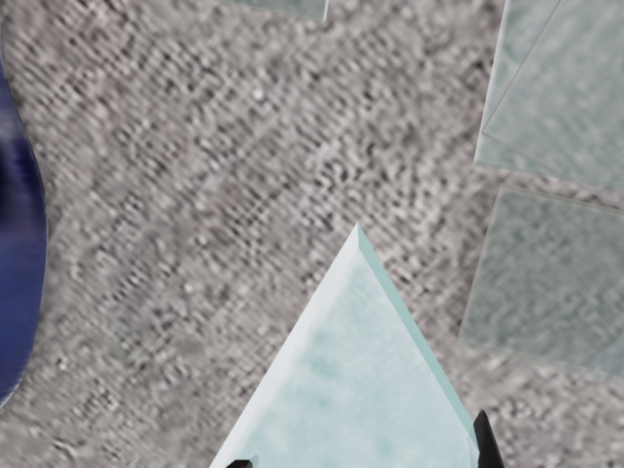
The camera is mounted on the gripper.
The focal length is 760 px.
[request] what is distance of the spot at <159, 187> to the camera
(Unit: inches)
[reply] 9.1 in
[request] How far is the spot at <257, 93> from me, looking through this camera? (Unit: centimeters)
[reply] 21.6 cm
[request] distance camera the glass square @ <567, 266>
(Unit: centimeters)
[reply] 20.9 cm
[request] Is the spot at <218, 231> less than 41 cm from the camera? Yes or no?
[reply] yes
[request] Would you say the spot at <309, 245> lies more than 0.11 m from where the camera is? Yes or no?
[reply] yes
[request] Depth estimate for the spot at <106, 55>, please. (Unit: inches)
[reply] 8.7 in
